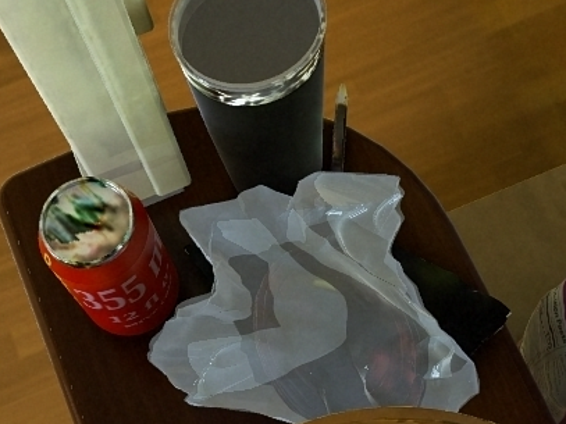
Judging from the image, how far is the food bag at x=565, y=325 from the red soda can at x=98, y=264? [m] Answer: Roughly 0.31 m in a straight line.
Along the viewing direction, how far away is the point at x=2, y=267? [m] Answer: Depth: 1.91 m.
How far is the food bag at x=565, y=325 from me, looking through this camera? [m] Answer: It's roughly 0.75 m from the lens.
